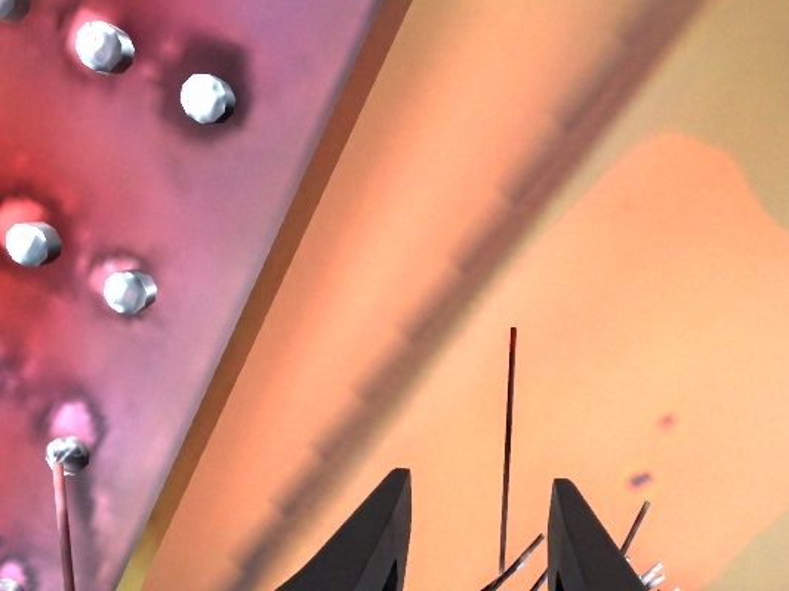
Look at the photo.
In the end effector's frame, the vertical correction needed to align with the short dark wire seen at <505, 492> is 1.8 cm down.
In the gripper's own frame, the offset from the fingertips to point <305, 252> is 3.9 cm left, 3.3 cm up and 3.5 cm forward.
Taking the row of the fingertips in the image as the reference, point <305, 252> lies above it.
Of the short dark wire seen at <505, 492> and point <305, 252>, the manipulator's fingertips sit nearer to the short dark wire seen at <505, 492>.
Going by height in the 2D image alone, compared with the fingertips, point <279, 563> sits lower.
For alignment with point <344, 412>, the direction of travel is left.
